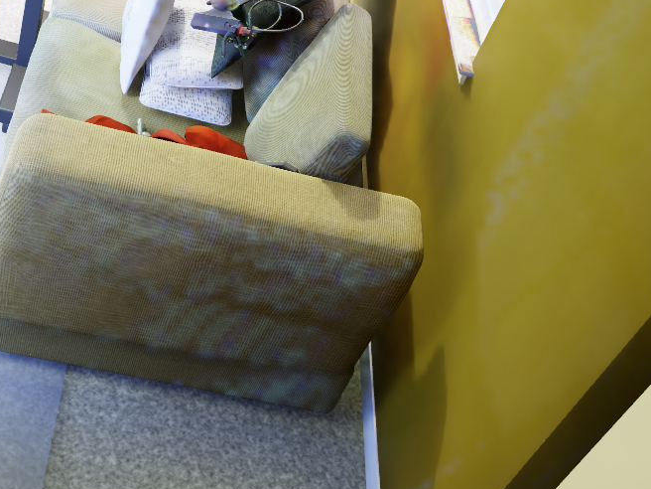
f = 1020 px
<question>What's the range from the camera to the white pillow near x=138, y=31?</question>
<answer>approx. 2.69 m</answer>
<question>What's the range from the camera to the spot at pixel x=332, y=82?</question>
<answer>approx. 2.42 m</answer>
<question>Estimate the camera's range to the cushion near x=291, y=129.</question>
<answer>approx. 2.46 m</answer>
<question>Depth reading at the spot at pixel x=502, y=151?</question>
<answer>approx. 2.32 m</answer>
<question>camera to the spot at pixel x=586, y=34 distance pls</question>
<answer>approx. 2.04 m</answer>
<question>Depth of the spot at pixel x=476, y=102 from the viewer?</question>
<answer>approx. 2.54 m</answer>
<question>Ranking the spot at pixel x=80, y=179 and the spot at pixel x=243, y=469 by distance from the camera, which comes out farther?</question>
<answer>the spot at pixel x=243, y=469</answer>
